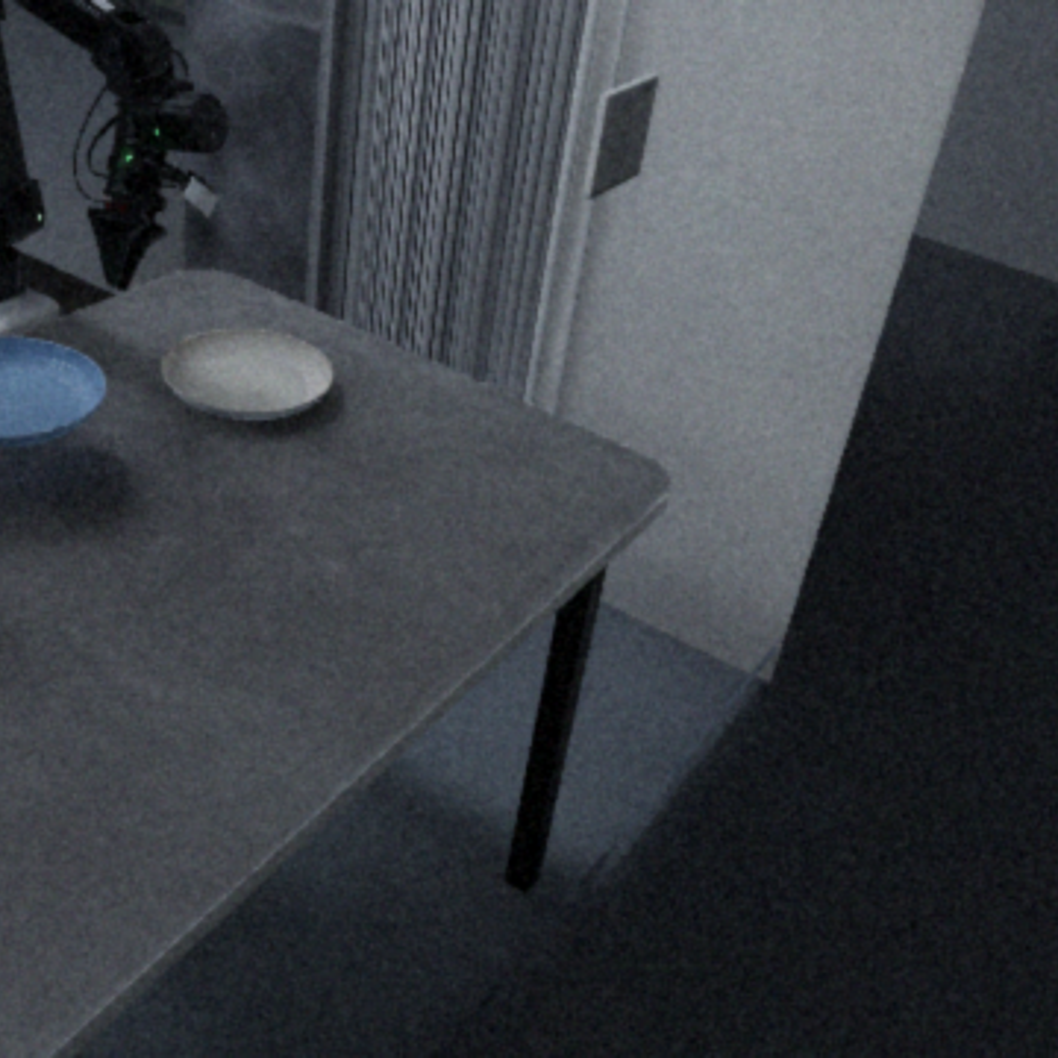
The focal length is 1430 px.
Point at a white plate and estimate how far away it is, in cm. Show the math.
Position in the image: (227, 371)
Edge pixels: (161, 374), (331, 374)
Span in pixels = 331 - 161 = 170 px
True span ~ 19.7 cm
Depth = focal length * true span / span in pixels = 1430 * 19.7 / 170 = 165.7 cm
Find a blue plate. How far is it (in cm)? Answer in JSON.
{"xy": [42, 398], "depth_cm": 147.6}
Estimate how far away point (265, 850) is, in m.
1.113
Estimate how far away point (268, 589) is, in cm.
138.1
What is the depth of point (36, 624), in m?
1.293
